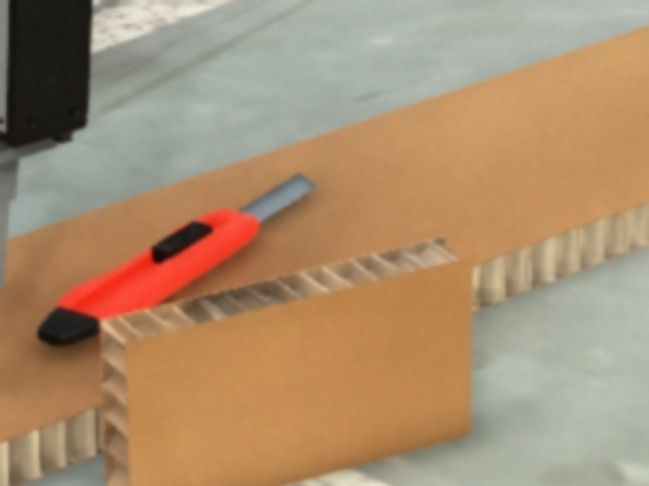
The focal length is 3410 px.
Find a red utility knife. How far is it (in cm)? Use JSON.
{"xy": [225, 236], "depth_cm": 172.9}
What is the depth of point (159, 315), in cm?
154.1
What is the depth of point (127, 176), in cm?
189.9
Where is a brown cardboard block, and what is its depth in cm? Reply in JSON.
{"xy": [180, 375], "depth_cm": 152.8}
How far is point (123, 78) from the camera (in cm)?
202.8
